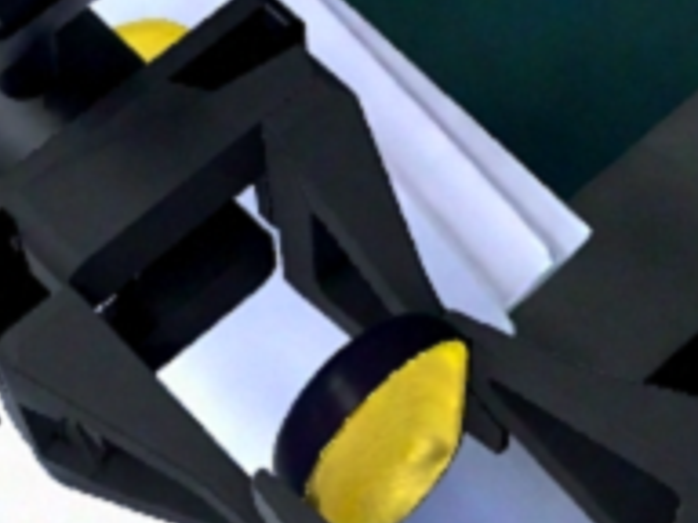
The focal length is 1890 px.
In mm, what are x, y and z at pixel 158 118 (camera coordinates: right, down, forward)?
(-39, -29, 386)

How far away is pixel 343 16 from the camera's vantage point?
0.642m

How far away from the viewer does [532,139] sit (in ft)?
5.051

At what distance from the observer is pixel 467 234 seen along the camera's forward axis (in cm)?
59.4

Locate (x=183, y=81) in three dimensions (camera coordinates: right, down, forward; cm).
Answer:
(-3.4, -3.7, 39.4)

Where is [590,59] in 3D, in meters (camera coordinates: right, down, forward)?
(0.198, -0.165, 1.573)

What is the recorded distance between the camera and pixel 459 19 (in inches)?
62.78

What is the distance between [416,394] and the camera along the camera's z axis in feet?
1.257

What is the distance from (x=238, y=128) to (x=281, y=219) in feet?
0.119

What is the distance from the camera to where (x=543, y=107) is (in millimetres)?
1553

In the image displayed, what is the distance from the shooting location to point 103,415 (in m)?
0.361

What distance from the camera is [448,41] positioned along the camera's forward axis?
1585mm

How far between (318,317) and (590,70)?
1035 mm

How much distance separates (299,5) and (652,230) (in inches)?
26.73

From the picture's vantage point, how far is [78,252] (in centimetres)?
36.8
